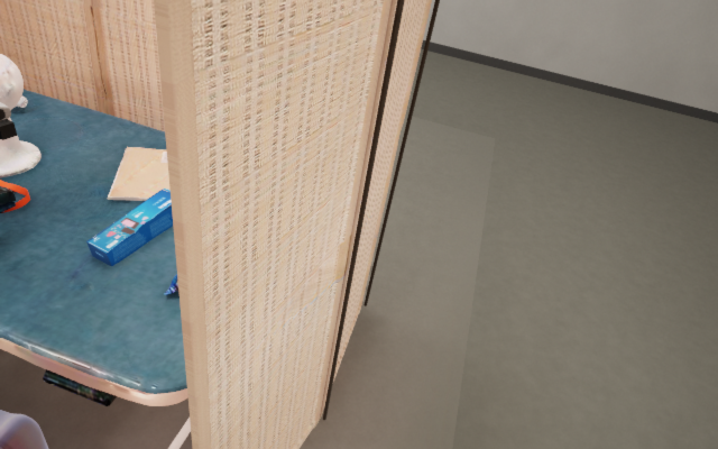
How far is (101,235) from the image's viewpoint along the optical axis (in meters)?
1.005

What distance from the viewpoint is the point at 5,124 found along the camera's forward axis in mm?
876

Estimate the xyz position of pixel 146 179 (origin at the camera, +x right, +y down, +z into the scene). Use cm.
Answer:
(-50.7, -10.8, 121.8)

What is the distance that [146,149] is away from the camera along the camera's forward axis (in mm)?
1309

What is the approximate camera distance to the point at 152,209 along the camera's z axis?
107.2 centimetres

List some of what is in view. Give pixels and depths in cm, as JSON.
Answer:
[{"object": "blue box", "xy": [137, 229], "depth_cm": 102.8}]

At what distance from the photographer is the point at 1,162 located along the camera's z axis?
1.161 metres

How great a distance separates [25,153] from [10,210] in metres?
0.201

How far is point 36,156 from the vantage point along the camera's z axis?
121.8cm

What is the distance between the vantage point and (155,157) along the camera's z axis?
129.3 centimetres

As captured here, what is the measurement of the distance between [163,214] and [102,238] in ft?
0.422

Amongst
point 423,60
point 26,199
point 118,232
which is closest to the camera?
point 118,232

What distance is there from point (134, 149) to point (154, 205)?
11.76 inches

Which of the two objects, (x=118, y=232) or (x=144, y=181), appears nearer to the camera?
(x=118, y=232)

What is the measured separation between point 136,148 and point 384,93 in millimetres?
702

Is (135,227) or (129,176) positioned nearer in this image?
(135,227)

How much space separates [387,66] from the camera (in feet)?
3.086

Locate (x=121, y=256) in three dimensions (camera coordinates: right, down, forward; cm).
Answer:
(-46.9, 6.3, 100.9)
